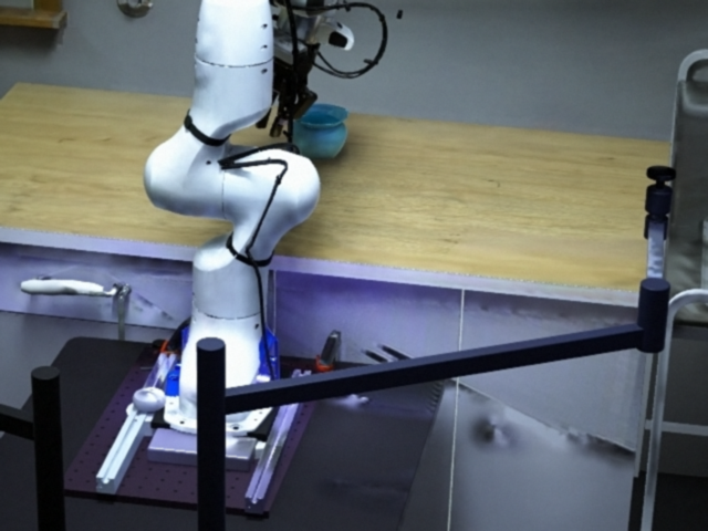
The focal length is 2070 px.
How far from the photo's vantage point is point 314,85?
4.22m

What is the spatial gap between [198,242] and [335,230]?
0.747ft

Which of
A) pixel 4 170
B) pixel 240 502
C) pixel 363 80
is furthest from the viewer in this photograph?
pixel 363 80

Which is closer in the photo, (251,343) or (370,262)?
(251,343)

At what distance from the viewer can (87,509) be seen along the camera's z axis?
2.88m

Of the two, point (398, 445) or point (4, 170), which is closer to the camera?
point (398, 445)

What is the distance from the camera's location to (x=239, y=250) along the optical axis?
117.03 inches

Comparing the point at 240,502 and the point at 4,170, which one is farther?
the point at 4,170

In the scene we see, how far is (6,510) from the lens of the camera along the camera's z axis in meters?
2.87

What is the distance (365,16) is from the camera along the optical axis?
4.14 metres

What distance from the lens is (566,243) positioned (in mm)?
3344

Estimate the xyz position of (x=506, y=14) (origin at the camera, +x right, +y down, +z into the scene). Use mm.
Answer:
(302, -497, 4100)

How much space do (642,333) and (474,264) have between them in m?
0.68

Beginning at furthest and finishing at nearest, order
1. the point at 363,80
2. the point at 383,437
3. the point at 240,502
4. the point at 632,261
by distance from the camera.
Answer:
the point at 363,80 → the point at 632,261 → the point at 383,437 → the point at 240,502

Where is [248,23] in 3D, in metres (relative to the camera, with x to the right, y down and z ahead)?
(-0.146, -0.333, 2.848)

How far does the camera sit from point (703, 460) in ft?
14.64

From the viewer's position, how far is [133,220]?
3.37m

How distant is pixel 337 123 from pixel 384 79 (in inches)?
24.37

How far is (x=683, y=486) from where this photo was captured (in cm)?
444.2

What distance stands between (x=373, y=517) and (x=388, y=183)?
2.711 feet

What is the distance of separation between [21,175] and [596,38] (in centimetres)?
122.8

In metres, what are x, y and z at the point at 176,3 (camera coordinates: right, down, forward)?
(-0.359, -0.529, 4.184)

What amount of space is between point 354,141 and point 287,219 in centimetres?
79.0
